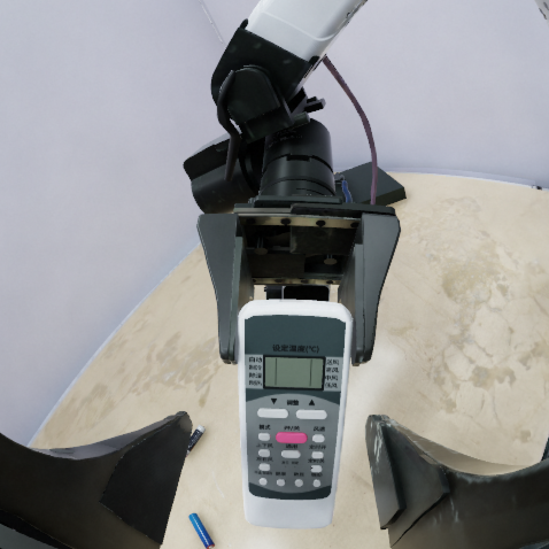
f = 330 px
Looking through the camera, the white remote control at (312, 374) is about 14.4 cm away.
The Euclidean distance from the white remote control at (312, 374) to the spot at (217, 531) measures 24.3 cm.
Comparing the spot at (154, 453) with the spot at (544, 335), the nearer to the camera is the spot at (154, 453).
